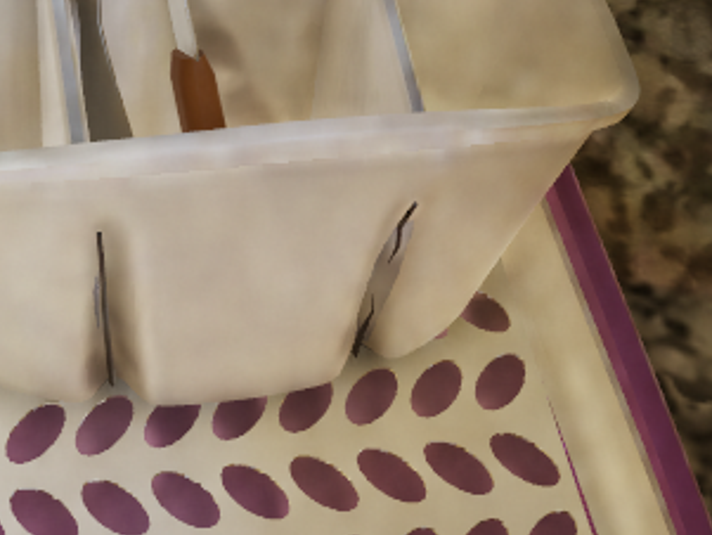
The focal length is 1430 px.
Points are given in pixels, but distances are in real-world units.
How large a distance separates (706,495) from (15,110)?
202 mm

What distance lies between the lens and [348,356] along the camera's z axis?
370mm

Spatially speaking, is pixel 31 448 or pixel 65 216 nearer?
pixel 65 216

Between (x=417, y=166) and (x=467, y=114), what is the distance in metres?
0.017

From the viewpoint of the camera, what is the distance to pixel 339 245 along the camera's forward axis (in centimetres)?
31.1

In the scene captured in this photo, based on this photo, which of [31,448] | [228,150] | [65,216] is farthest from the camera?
[31,448]

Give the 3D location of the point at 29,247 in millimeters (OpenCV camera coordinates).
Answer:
(-69, -4, 297)

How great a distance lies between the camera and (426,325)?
0.364 m

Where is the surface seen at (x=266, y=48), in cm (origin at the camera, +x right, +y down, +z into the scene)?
(-2.4, -5.8, 37.9)

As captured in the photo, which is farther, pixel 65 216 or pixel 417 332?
pixel 417 332

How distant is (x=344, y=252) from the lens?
314 millimetres

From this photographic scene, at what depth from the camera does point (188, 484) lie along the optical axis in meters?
0.347

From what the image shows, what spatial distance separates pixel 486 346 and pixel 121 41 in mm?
123

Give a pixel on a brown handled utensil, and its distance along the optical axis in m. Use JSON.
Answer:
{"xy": [199, 93], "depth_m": 0.332}

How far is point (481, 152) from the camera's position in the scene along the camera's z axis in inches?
11.94

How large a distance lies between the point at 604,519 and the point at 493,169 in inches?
3.79

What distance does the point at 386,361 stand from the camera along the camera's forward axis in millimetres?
371

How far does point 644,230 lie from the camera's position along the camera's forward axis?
42.1 cm
